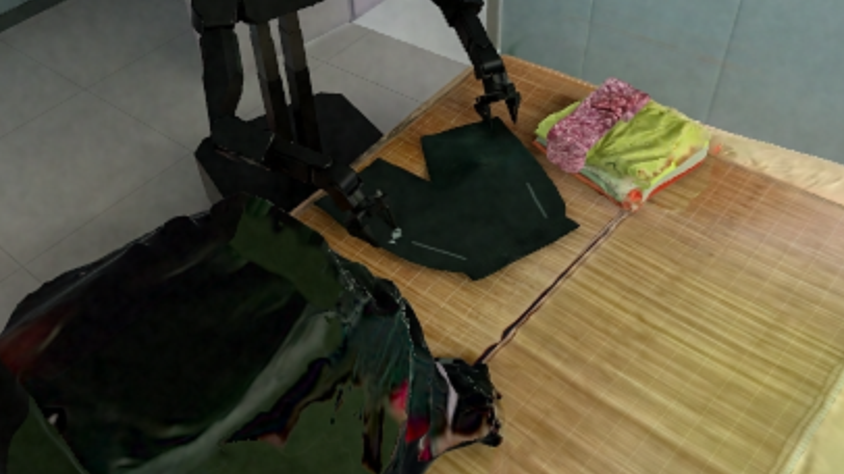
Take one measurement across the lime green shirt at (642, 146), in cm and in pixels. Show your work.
Real size ≈ 28.3 cm
Edge pixels: (602, 176), (686, 116)
Apparent size = √((686 − 602)² + (176 − 116)²) = 103 px
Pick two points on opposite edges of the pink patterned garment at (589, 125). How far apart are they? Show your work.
Real size ≈ 29.9 cm
Edge pixels: (553, 162), (629, 85)
Apparent size = √((629 − 553)² + (162 − 85)²) = 108 px
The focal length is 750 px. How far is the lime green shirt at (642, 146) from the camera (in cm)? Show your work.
Depth = focal length × real size ÷ apparent size = 750 × 28.3 ÷ 103 = 206.1 cm
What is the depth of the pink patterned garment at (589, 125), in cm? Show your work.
Depth = focal length × real size ÷ apparent size = 750 × 29.9 ÷ 108 = 207.6 cm
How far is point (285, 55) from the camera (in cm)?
234.5
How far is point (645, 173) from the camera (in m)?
1.847
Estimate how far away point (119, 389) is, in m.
1.273
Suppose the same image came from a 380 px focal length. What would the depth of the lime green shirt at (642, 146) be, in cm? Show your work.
Depth = focal length × real size ÷ apparent size = 380 × 28.3 ÷ 103 = 104.4 cm
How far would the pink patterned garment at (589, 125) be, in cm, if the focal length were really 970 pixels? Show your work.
Depth = focal length × real size ÷ apparent size = 970 × 29.9 ÷ 108 = 268.5 cm
